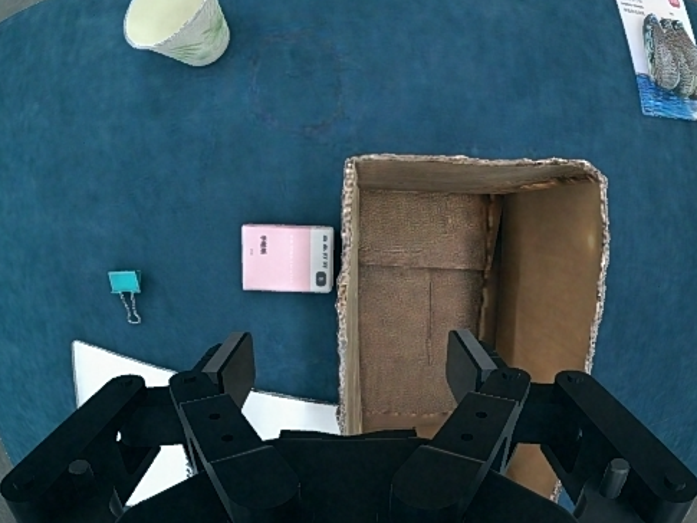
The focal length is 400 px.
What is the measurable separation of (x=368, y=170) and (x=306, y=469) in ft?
0.529

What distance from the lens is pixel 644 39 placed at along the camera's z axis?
297 millimetres

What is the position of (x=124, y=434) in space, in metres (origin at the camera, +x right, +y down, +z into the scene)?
(-0.064, 0.051, 0.096)

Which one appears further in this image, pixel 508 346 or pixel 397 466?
pixel 508 346

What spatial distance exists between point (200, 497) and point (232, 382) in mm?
62

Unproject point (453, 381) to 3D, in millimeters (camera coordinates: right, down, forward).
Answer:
(38, 44, 139)

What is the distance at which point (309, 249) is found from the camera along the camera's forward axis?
12.41 inches

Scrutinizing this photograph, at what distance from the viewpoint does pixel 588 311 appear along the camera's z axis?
191 millimetres

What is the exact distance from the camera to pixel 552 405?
0.313 feet

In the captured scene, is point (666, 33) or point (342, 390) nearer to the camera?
point (342, 390)

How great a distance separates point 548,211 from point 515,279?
0.077m

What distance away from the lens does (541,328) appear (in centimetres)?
24.9

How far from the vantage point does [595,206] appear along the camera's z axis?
18.0cm

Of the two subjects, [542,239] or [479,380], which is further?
[542,239]

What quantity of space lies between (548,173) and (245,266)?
0.767 feet

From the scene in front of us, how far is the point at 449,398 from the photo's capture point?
0.351 m

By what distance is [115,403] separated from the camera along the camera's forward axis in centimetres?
8.8
